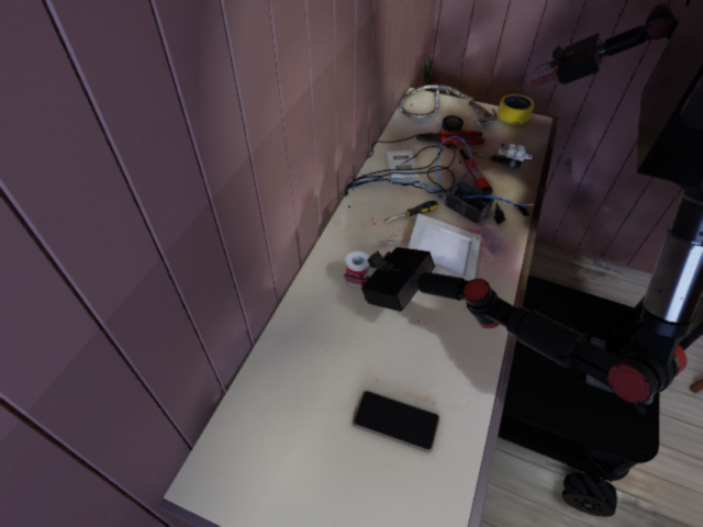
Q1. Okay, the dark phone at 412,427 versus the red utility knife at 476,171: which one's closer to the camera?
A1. The dark phone.

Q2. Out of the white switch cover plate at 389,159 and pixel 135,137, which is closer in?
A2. Pixel 135,137.

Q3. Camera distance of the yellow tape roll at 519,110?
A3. 146 centimetres.

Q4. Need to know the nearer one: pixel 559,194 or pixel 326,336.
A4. Pixel 326,336.

